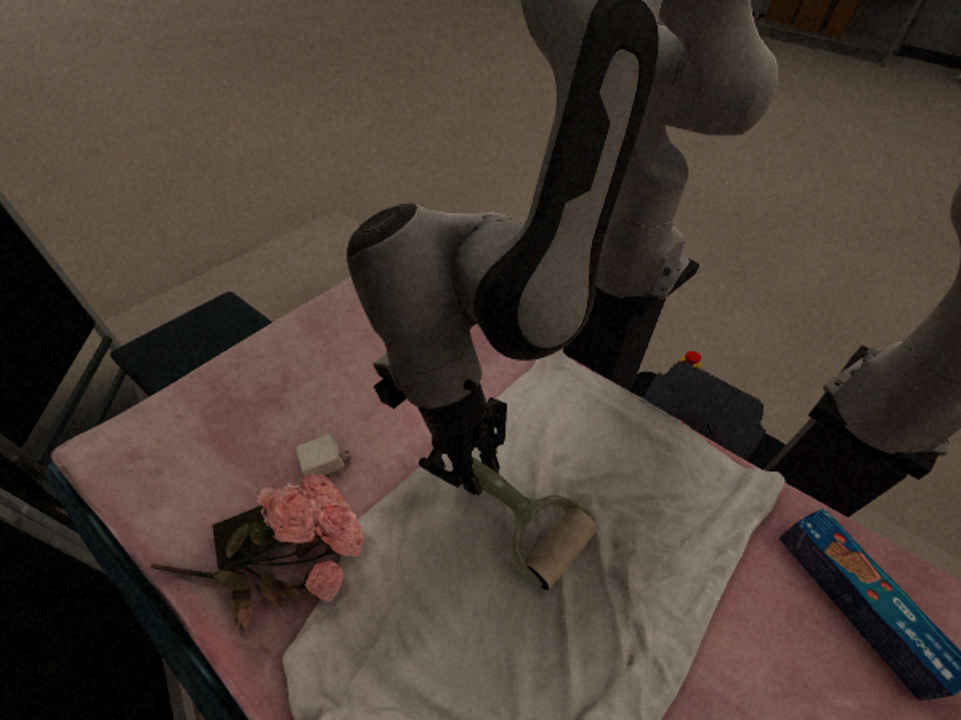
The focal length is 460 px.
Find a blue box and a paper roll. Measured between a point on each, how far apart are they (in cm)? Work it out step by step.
Blue box: pixel (809, 537), depth ≈ 58.2 cm
Paper roll: pixel (579, 526), depth ≈ 57.7 cm
Gap in the image plane ≈ 28.8 cm
Depth gap = 58.2 - 57.7 = 0.5 cm
Distance = √(gap in the image plane² + depth gap²) = √(28.8² + 0.5²) = 28.8 cm
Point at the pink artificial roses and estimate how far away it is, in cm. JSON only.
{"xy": [329, 520], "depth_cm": 51.7}
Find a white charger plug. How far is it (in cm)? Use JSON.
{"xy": [313, 457], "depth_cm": 65.1}
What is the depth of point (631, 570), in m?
0.58
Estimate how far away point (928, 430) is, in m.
0.66
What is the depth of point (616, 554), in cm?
60.5
